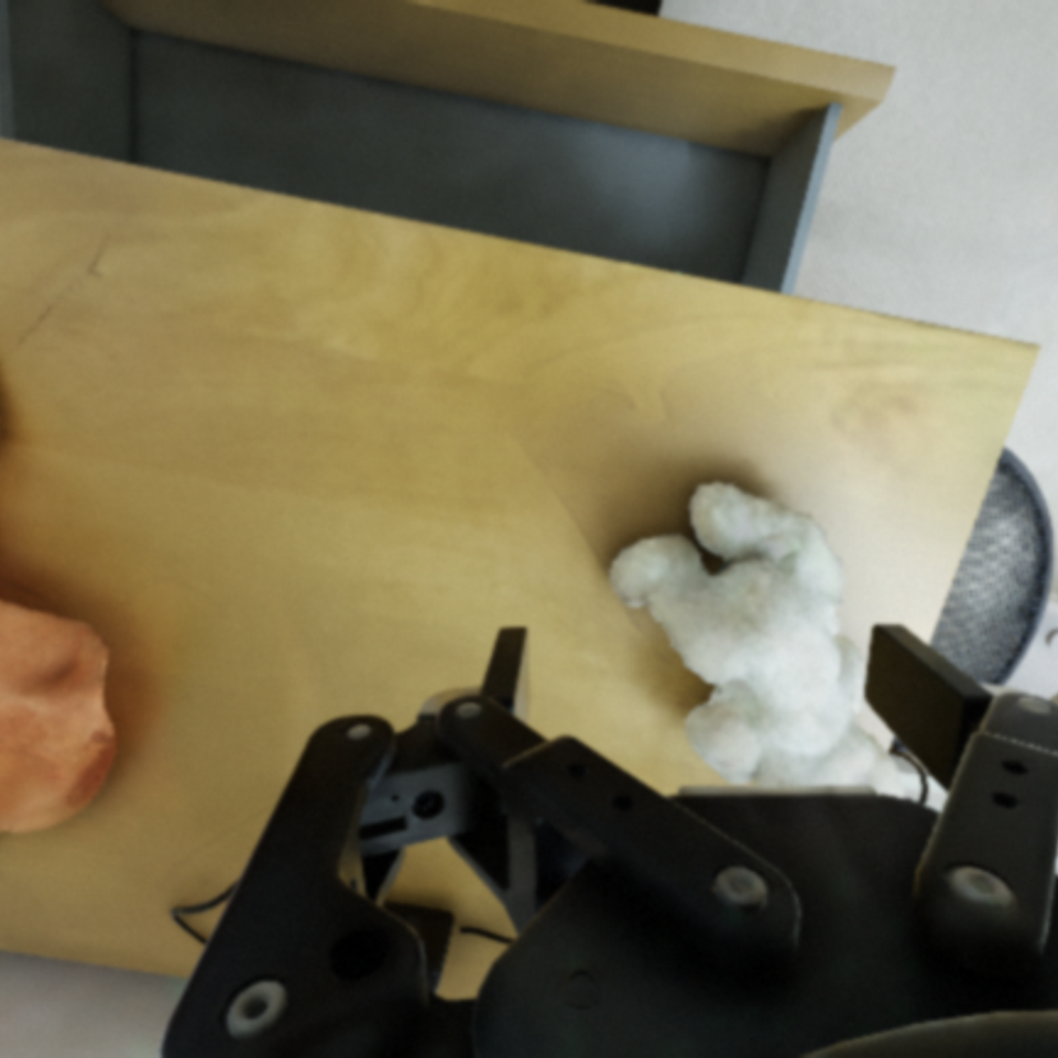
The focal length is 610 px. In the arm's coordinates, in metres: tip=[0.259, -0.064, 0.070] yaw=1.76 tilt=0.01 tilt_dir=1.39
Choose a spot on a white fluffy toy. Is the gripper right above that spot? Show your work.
White fluffy toy: pixel (784, 586)
Spot straight below the gripper: (626, 504)
Error right in the image ≈ 0.059 m
Error up in the image ≈ -0.020 m
Image right, in the arm's axes = (cos(yaw), sin(yaw)) = (cos(1.76), sin(1.76)) = (-0.188, 0.982)
Image up, in the arm's axes = (-sin(yaw), cos(yaw)) = (-0.982, -0.188)
Move = error right × image right + error up × image up = 0.059 × (-0.188, 0.982) + (-0.020) × (-0.982, -0.188) = (0.009, 0.062) m
New position = tip + move = (0.259, -0.064) + (0.009, 0.062) = (0.268, -0.002) m
Distance to move = √(0.009² + 0.062²) = 0.063 m
Lined up (within 0.02 m)? 0.063 ≥ 0.02, so no
